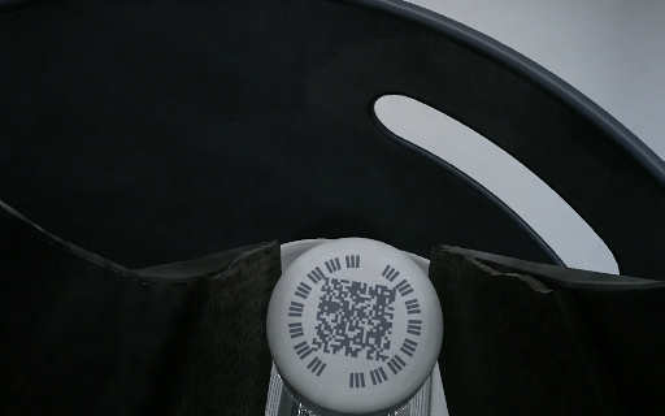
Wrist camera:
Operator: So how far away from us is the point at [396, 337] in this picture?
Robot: 89mm
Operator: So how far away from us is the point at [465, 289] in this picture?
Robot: 82mm
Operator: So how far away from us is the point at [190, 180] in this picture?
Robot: 166mm
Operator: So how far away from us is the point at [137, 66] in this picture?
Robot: 119mm
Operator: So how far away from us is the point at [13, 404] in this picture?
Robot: 23mm
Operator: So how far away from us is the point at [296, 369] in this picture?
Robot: 87mm
